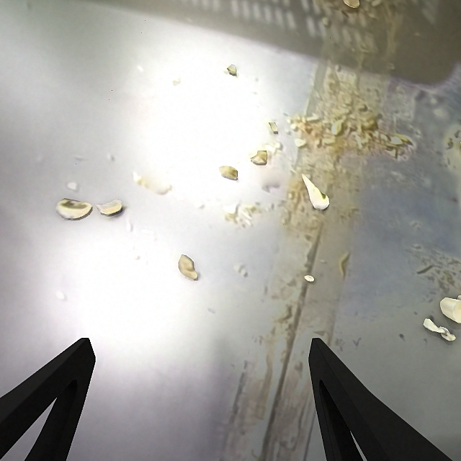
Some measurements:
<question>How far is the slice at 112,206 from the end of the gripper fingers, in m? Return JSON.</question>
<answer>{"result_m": 0.183}</answer>
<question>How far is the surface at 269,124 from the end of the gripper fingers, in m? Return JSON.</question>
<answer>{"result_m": 0.229}</answer>
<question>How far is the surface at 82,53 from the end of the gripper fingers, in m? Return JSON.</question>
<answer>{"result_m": 0.329}</answer>
